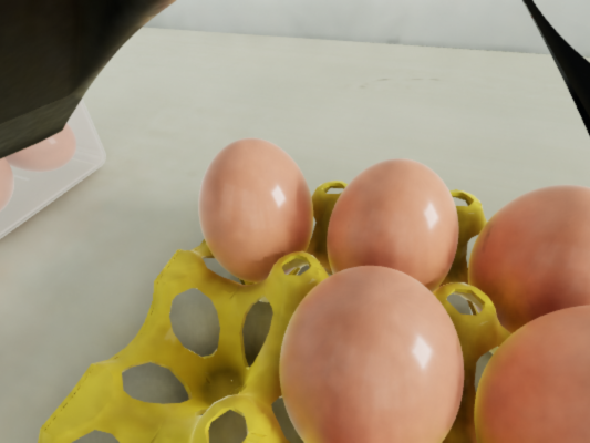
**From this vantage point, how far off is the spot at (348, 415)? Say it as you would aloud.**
Six centimetres

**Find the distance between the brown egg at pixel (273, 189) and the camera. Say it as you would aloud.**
Eleven centimetres

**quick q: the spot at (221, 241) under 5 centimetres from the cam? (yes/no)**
No

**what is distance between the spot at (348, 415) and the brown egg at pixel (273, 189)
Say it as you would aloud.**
Seven centimetres

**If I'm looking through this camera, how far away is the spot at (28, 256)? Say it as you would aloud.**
Nineteen centimetres

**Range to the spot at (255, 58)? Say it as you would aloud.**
Forty-one centimetres

